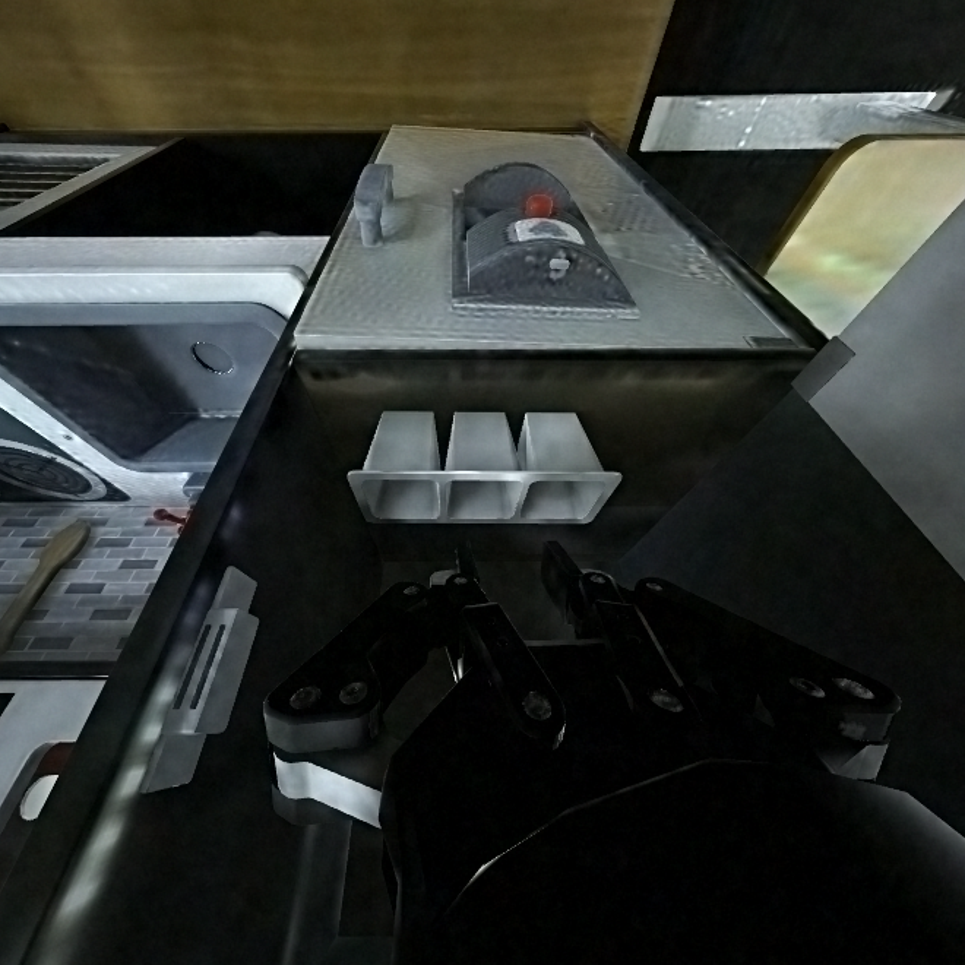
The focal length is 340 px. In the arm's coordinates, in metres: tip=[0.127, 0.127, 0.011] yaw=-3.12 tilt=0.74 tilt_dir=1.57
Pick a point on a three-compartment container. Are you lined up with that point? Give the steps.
Three-compartment container: pixel (486, 486)
Where the gripper would land if lowered straight down: (493, 432)
Error right in the image ≈ -0.004 m
Error up in the image ≈ -0.016 m
Image right, in the arm's axes = (cos(yaw), sin(yaw)) = (cos(-3.12), sin(-3.12)) = (-1.000, -0.022)
Image up, in the arm's axes = (-sin(yaw), cos(yaw)) = (0.022, -1.000)
Move = error right × image right + error up × image up = -0.004 × (-1.000, -0.022) + (-0.016) × (0.022, -1.000) = (0.004, 0.016) m
Target = tip + move = (0.127, 0.127) + (0.004, 0.016) = (0.131, 0.143) m
Length of the move = √(0.004² + 0.016²) = 0.016 m
Lined up (within 0.02 m)? 0.016 < 0.02, so yes
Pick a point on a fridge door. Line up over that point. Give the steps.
Fridge door: pixel (499, 206)
Where the gripper would land if lowered straight down: (493, 432)
Error right in the image ≈ 0.013 m
Error up in the image ≈ 0.055 m
Image right, in the arm's axes = (cos(yaw), sin(yaw)) = (cos(-3.12), sin(-3.12)) = (-1.000, -0.022)
Image up, in the arm's axes = (-sin(yaw), cos(yaw)) = (0.022, -1.000)
Move = error right × image right + error up × image up = 0.013 × (-1.000, -0.022) + 0.055 × (0.022, -1.000) = (-0.012, -0.055) m
Target = tip + move = (0.127, 0.127) + (-0.012, -0.055) = (0.115, 0.072) m
Length of the move = √((-0.012)² + (-0.055)²) = 0.056 m
Lined up before moving (within 0.02 m)? 0.056 ≥ 0.02, so no
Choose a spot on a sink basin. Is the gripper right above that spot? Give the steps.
Sink basin: pixel (126, 401)
Where the gripper would land if lowered straight down: (493, 432)
Error right in the image ≈ -0.367 m
Error up in the image ≈ -0.097 m, ignoring height (the point only appears above the landing spot because of the viewpoint)
Image right, in the arm's axes = (cos(yaw), sin(yaw)) = (cos(-3.12), sin(-3.12)) = (-1.000, -0.022)
Image up, in the arm's axes = (-sin(yaw), cos(yaw)) = (0.022, -1.000)
Move = error right × image right + error up × image up = -0.367 × (-1.000, -0.022) + (-0.097) × (0.022, -1.000) = (0.365, 0.105) m
Target = tip + move = (0.127, 0.127) + (0.365, 0.105) = (0.492, 0.232) m
Length of the move = √(0.365² + 0.105²) = 0.380 m
Lined up (within 0.02 m)? 0.380 ≥ 0.02, so no
